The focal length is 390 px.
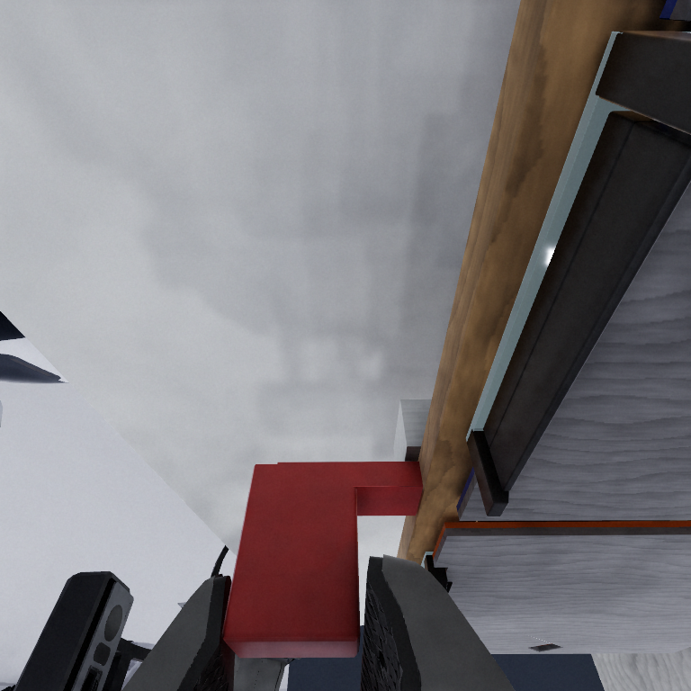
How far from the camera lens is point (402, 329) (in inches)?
6.20

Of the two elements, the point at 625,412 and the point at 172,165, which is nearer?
the point at 625,412

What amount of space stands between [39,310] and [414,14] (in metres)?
0.161

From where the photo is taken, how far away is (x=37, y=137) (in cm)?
11.0

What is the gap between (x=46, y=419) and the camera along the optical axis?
1.331 m

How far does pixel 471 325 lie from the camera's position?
59 millimetres

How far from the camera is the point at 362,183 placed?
0.119m

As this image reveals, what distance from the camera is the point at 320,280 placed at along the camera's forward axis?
142mm

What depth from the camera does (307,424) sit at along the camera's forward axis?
200 mm

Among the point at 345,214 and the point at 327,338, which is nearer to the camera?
the point at 345,214

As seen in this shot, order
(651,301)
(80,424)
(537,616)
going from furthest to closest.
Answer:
(80,424) > (537,616) > (651,301)

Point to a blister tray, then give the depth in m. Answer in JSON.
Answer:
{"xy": [605, 171], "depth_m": 0.039}

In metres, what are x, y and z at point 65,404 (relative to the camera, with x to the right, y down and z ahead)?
(-0.917, 0.193, 1.273)

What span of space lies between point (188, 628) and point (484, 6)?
14.7cm

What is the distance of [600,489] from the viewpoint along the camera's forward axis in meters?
0.081

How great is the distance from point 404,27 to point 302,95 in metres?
0.029

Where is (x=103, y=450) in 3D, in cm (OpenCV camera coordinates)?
(-90.7, 39.4, 146.0)

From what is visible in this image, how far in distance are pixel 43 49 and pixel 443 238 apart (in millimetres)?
119
